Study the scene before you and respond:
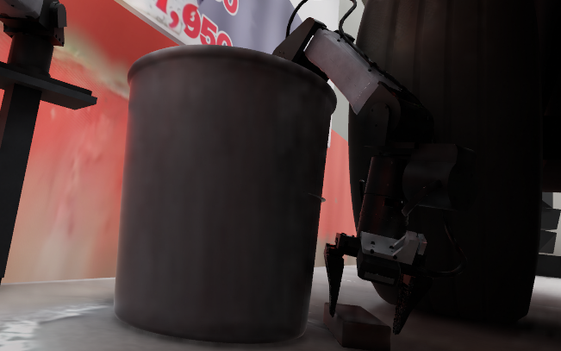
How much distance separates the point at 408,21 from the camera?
2.293 feet

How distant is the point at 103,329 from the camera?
463mm

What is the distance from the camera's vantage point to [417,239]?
468 millimetres

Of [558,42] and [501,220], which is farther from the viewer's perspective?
[558,42]

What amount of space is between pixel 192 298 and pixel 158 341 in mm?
52

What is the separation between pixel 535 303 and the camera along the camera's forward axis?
1384 mm

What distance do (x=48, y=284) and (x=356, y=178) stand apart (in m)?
0.537

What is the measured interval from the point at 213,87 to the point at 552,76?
0.965 m

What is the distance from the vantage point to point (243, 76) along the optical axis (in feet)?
1.512

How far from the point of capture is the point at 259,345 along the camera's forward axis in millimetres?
480

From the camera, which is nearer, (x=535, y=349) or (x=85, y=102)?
(x=535, y=349)

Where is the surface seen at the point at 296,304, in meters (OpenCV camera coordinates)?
(0.017, 0.146, 0.511)

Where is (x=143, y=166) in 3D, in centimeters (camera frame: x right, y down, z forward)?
(-15.6, -1.0, 48.1)

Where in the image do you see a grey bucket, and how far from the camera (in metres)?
(255, 251), 0.468 metres

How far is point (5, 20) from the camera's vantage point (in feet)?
2.019

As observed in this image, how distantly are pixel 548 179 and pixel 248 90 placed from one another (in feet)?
4.805

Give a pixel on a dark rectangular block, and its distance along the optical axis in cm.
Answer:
(352, 319), 54.1 cm

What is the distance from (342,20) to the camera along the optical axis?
0.702 m
